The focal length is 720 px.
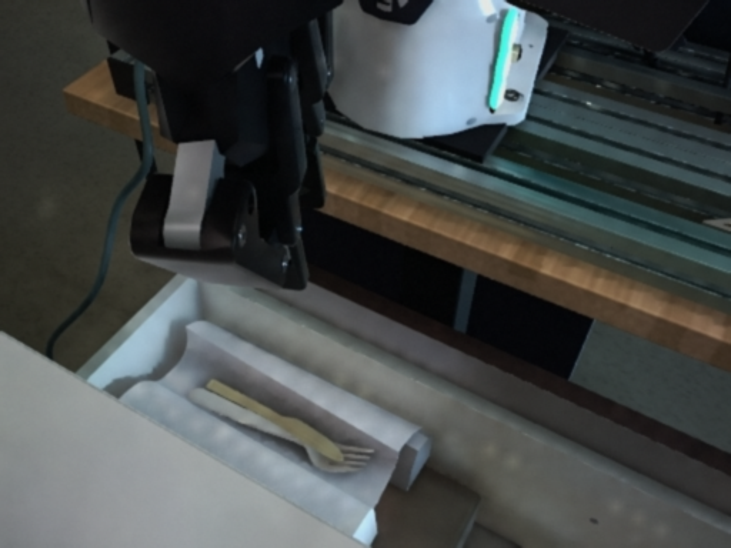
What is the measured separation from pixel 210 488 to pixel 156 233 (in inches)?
5.34

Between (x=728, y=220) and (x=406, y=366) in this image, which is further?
(x=406, y=366)

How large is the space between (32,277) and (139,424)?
4.365 feet

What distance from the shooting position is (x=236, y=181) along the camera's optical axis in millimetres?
179

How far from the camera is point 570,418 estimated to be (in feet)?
1.827

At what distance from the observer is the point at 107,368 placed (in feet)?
2.048

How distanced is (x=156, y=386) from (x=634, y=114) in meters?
0.462

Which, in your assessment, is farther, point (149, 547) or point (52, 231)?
point (52, 231)

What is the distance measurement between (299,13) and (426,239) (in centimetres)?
39.1

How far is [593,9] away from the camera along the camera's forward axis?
109 millimetres

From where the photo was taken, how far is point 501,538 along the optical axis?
2.336 ft

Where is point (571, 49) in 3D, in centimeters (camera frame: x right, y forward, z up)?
(18.0, 63.3, 19.7)

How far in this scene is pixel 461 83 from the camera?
52.2 cm

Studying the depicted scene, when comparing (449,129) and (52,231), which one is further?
(52,231)

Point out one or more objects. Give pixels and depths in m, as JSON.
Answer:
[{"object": "pale yellow plastic knife", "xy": [314, 443], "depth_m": 0.612}, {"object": "white utensil", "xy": [326, 464], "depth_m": 0.611}]

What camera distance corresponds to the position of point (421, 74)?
1.680 ft

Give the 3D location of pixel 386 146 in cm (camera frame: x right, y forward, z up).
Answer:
(1.6, 54.3, 9.6)

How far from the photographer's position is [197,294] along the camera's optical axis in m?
0.707
